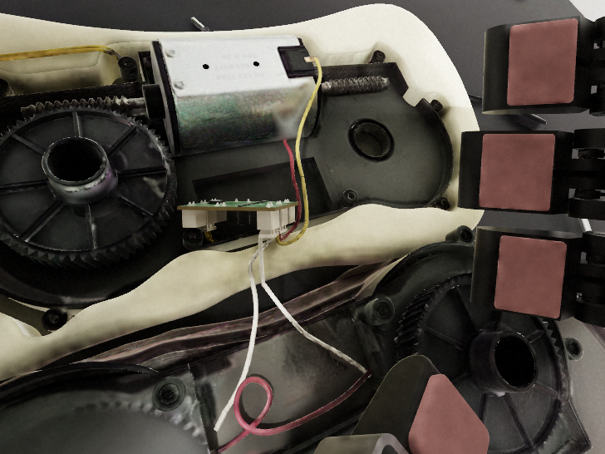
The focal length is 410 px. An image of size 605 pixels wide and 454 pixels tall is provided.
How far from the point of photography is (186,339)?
0.518ft

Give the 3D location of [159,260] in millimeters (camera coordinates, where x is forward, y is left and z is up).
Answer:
(173, 57, -13)

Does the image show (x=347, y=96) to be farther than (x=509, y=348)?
Yes

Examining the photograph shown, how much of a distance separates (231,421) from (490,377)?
0.087m

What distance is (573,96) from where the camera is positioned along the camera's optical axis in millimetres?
110

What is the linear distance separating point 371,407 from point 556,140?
0.307 feet

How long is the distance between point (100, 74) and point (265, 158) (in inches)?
3.19

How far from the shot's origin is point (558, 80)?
0.110 metres

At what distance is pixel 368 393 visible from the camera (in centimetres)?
15.4

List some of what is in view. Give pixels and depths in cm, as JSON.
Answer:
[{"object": "silver motor", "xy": [225, 95], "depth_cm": 17.4}, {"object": "black gear", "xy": [84, 188], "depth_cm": 15.2}, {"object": "red wire", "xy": [256, 431], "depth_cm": 13.6}, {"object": "circuit board", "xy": [282, 209], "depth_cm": 16.4}]

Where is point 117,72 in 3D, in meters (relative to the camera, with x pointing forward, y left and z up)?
(0.204, 0.090, 0.076)

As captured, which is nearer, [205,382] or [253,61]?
[205,382]

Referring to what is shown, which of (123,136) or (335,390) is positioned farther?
(123,136)

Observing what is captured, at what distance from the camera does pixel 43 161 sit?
0.149 metres

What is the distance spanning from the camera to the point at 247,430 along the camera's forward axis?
0.136 m

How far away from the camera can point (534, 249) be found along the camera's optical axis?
119 mm

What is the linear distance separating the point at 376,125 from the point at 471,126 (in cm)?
5.6

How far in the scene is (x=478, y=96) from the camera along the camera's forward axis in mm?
308
